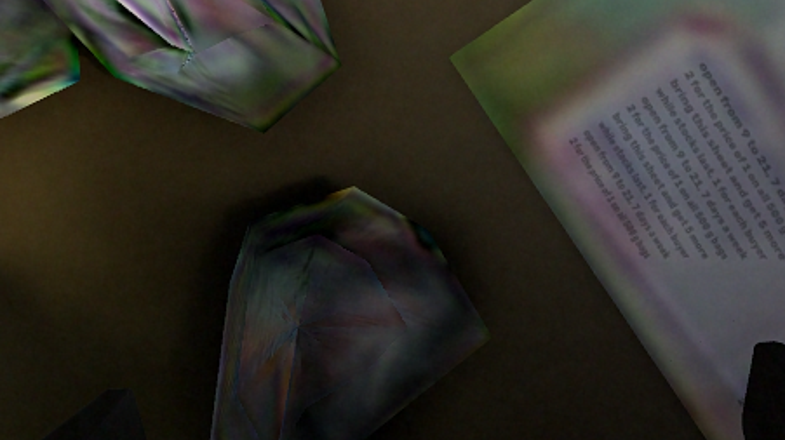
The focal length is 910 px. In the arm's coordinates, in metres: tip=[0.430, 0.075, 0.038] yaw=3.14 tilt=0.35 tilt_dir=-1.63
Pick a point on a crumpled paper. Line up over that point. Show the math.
Crumpled paper: at (331, 315)
Going straight down, the gripper lands at: (438, 284)
Offset right in the image ≈ -0.018 m
Offset up in the image ≈ -0.003 m
Image right, in the arm's axes = (cos(yaw), sin(yaw)) = (cos(3.14), sin(3.14)) = (-1.000, 0.002)
Image up, in the arm's axes = (-sin(yaw), cos(yaw)) = (-0.002, -1.000)
Move = offset right * image right + offset up * image up = -0.018 * (-1.000, 0.002) + (-0.003) * (-0.002, -1.000) = (0.018, 0.003) m
Goal = tip + move = (0.430, 0.075) + (0.018, 0.003) = (0.448, 0.078) m
Distance to move = sqrt(0.018^2 + 0.003^2) = 0.018 m
Lined up before the move (within 0.02 m)? 0.018 < 0.02, so yes
